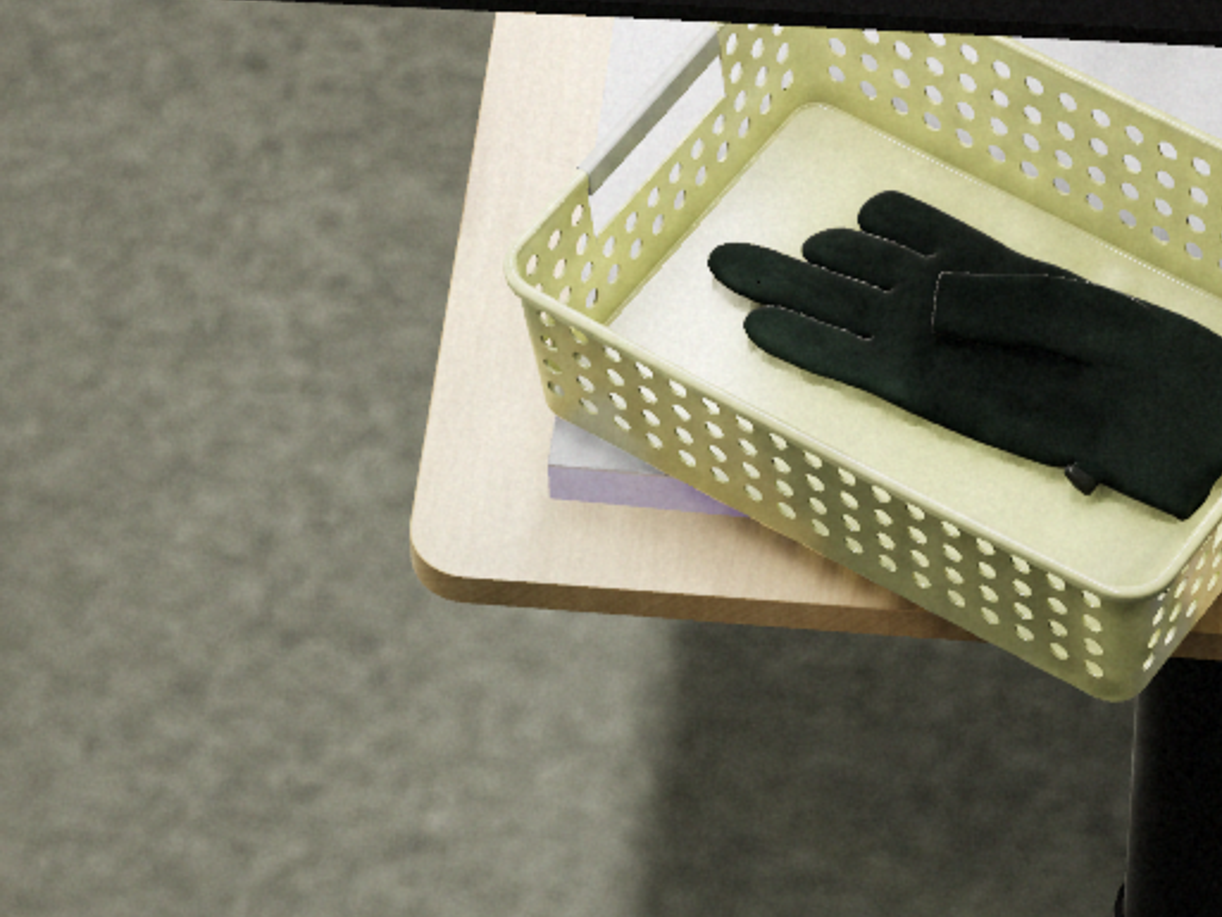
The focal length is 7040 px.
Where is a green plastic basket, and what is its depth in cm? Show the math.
Location: (1085, 589)
Endpoints: (820, 554), (1074, 68)
Size in the image = √((1074 − 820)² + (554 − 68)²) = 548 px
Physical size ≈ 21.3 cm
Depth = focal length × physical size ÷ size in the image = 7040 × 21.3 ÷ 548 = 273.6 cm
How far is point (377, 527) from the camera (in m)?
3.408
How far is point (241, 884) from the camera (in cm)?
327.6
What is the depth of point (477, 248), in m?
2.718
